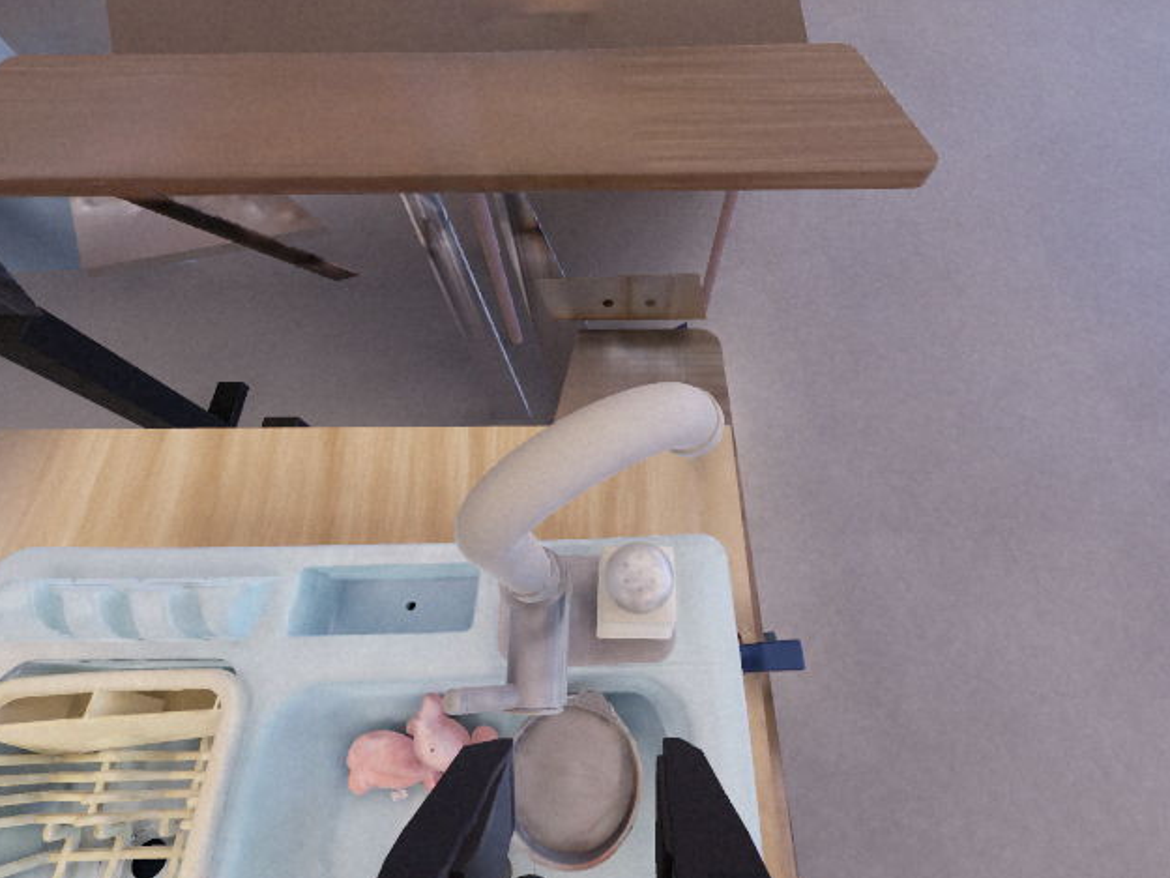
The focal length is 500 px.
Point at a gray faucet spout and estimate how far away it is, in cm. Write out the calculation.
Location: (682, 412)
Opposite edges: (480, 568), (683, 384)
Size in pixels = sqrt((683 - 480)^2 + (568 - 384)^2) = 274 px
Actual size: about 7.4 cm
Depth = focal length * actual size / size in pixels = 500 * 7.4 / 274 = 13.5 cm
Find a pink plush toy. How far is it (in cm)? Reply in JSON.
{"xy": [377, 759], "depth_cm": 26.4}
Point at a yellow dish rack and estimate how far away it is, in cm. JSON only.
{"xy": [58, 732], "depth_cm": 23.6}
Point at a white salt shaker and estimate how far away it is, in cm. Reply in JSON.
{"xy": [626, 586], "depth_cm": 17.7}
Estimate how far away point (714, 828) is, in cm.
10.1
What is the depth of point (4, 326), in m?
0.73
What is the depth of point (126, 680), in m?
0.23
